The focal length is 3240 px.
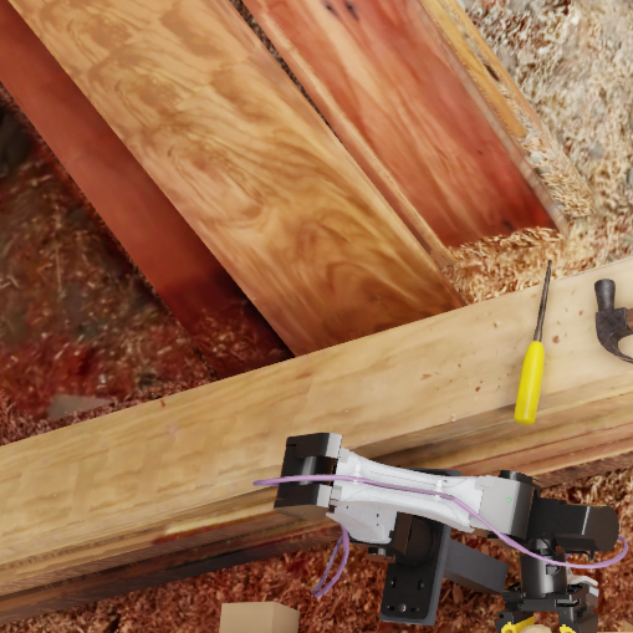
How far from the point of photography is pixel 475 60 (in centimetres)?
440.3

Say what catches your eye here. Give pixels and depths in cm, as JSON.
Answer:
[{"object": "tan leaning board", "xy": [270, 163], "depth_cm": 445.6}]

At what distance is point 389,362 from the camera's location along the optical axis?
4384mm

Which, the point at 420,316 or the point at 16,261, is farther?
the point at 16,261

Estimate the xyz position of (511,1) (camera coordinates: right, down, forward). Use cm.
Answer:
(28.5, -46.0, 473.4)

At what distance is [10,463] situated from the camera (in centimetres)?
469.8

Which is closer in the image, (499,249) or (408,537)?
(408,537)

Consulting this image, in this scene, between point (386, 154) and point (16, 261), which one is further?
point (16, 261)

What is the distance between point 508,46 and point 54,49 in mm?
712

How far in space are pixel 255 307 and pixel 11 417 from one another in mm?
528

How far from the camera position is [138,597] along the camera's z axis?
479.5cm

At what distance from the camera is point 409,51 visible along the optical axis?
4.379 m

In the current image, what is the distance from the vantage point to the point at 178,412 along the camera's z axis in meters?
4.558

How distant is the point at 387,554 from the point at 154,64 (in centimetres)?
74.3

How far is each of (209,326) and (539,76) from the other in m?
0.604

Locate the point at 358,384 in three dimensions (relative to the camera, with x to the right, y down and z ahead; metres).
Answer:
(0.057, 0.093, 4.400)

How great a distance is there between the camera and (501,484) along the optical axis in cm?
390.7

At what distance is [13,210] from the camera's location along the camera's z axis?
516.5 cm
